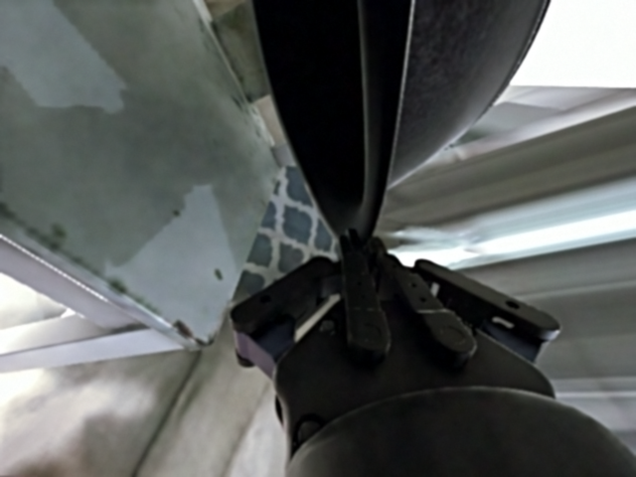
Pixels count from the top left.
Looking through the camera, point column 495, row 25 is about 3.2 inches away.
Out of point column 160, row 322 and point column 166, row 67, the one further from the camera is point column 166, row 67.
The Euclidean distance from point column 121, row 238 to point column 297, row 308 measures 3.7 inches.
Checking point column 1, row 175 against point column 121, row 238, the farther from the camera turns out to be point column 121, row 238.
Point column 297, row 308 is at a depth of 4.1 inches.
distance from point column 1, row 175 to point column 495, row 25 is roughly 7.2 inches
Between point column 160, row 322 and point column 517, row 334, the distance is 6.5 inches.
